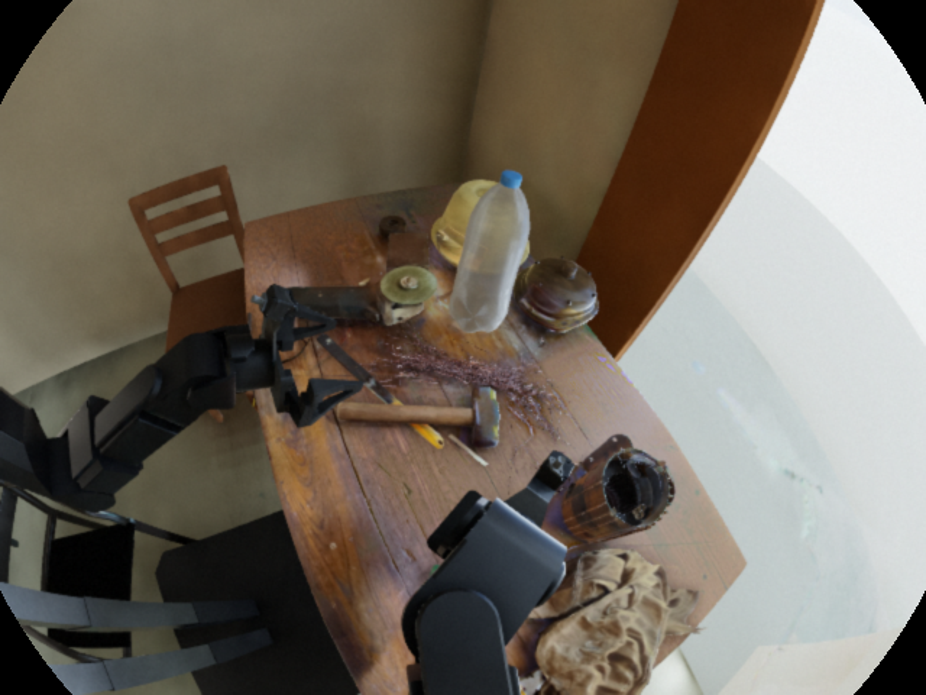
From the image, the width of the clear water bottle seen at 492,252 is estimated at 10.0 cm.
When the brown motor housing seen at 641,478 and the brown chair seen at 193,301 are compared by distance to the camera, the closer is the brown motor housing.
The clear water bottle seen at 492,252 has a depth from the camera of 54.3 cm.
